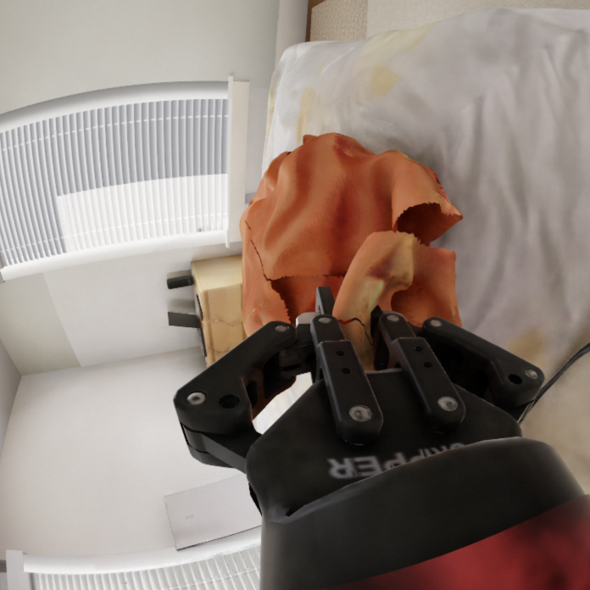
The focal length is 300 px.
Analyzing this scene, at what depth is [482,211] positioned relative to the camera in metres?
0.218

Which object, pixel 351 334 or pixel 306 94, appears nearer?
pixel 351 334

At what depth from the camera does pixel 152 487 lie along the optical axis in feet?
4.510

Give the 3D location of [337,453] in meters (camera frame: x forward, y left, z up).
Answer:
(0.067, -0.011, -0.039)

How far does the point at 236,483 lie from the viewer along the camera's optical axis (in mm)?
1403

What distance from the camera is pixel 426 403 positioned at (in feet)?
0.245

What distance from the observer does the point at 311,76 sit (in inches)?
15.91

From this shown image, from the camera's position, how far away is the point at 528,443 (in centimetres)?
3.7

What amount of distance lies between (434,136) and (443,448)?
0.274 meters

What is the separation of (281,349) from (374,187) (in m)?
0.187

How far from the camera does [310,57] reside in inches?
16.32

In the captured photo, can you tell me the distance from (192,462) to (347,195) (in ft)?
6.049

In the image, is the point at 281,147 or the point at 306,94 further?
the point at 281,147

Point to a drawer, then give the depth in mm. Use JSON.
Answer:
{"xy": [224, 298], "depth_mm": 1819}

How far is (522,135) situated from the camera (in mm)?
162

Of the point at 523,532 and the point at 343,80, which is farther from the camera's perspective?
the point at 343,80

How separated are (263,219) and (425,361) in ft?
0.907

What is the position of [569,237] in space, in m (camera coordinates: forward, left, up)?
(0.151, -0.194, 0.041)
